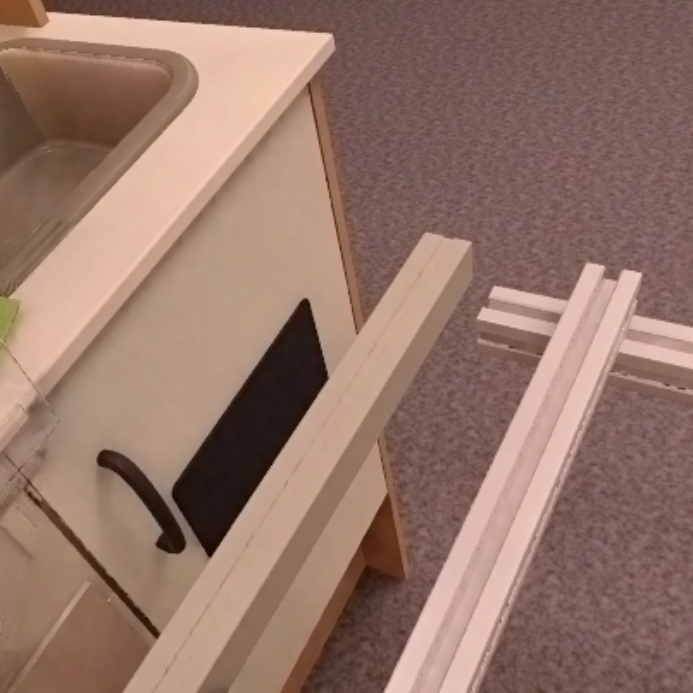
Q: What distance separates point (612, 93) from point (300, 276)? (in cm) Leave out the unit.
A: 118.3
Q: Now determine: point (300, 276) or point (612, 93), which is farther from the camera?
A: point (612, 93)
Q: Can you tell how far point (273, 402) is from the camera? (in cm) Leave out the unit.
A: 49.5
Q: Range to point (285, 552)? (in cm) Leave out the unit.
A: 23.4
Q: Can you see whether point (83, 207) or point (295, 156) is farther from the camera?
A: point (295, 156)
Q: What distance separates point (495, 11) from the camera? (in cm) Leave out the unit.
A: 175.7
